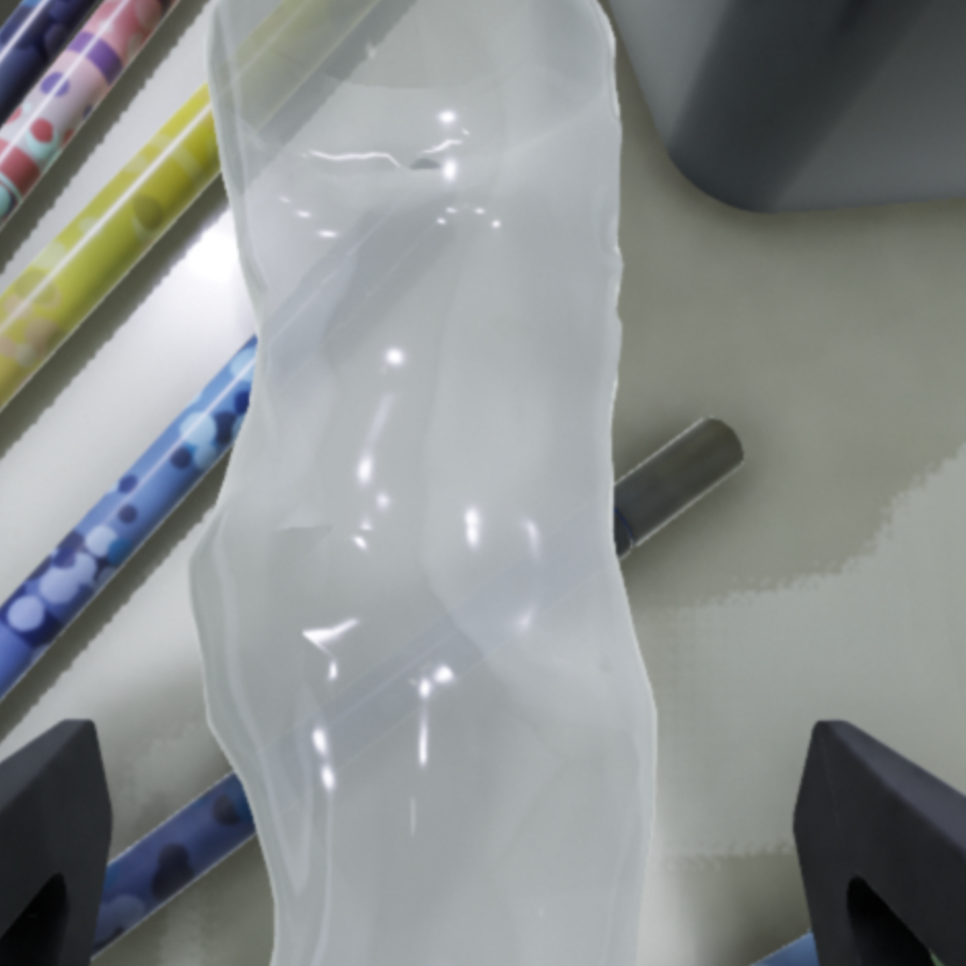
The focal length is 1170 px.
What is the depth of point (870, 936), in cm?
10.1
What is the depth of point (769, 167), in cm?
16.6
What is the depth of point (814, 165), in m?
0.165
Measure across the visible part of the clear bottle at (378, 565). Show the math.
Physical size ≈ 4.7 cm
Edge pixels: (187, 577), (615, 551)
Size in pixels = √((615 - 187)² + (577 - 551)²) = 429 px
